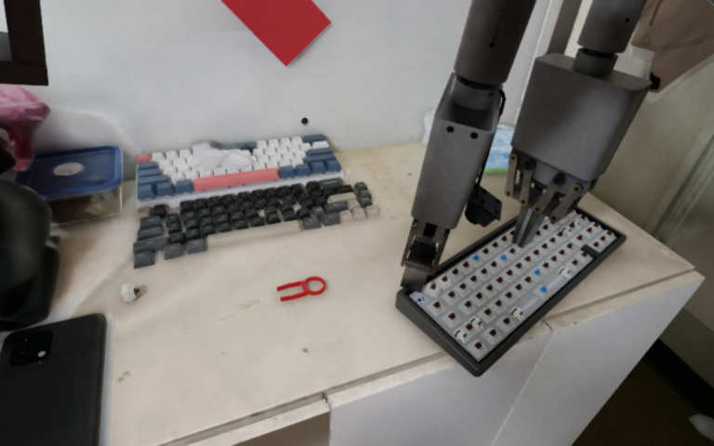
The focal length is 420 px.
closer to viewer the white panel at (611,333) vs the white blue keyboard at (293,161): The white panel.
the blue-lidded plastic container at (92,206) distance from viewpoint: 53.5 cm.
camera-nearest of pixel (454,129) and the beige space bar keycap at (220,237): Pixel (454,129).
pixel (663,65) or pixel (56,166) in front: Pixel (56,166).
